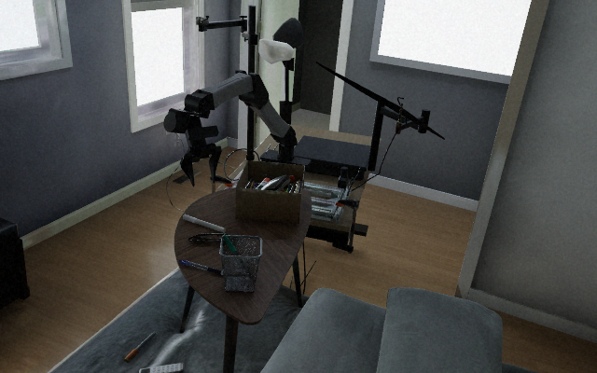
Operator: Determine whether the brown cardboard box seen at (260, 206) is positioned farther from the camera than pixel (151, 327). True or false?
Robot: false
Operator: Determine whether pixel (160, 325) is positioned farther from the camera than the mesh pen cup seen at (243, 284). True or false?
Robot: true
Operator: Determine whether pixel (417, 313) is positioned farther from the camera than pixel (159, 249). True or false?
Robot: false
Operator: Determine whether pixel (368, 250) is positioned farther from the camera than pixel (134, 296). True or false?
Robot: true
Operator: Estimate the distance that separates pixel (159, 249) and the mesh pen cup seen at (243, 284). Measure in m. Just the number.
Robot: 2.02
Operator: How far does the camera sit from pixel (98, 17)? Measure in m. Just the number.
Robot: 3.02
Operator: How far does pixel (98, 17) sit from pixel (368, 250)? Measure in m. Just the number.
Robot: 2.22
